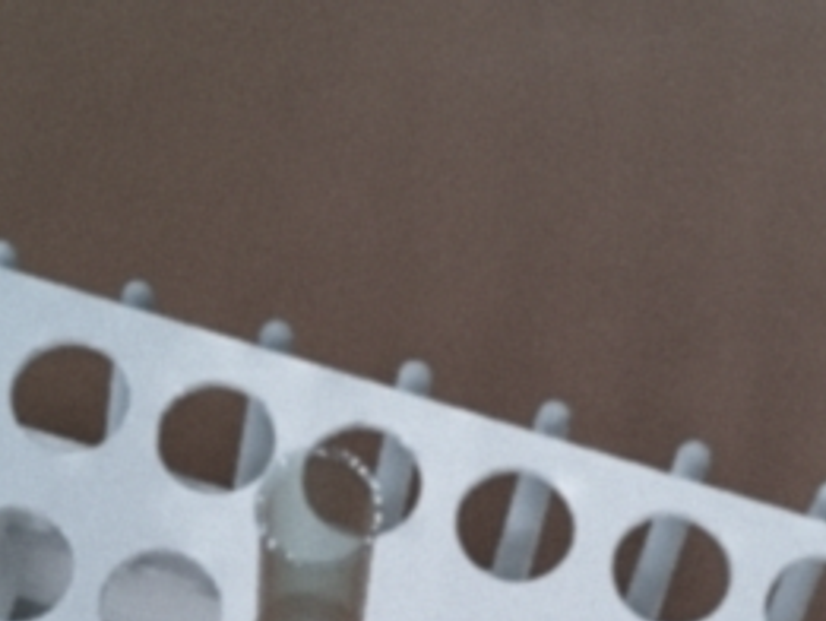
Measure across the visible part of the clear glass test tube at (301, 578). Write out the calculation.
True span ~ 1.9 cm
Opposite edges: (256, 578), (369, 578)
Span in pixels = 369 - 256 = 113 px
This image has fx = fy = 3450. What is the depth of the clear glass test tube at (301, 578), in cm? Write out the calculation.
Depth = focal length * true span / span in pixels = 3450 * 1.9 / 113 = 58.0 cm
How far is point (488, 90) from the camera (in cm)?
75.3
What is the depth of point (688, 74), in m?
0.76
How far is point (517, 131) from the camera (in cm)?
75.1
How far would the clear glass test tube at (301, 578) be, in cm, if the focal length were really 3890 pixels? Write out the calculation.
Depth = focal length * true span / span in pixels = 3890 * 1.9 / 113 = 65.4 cm
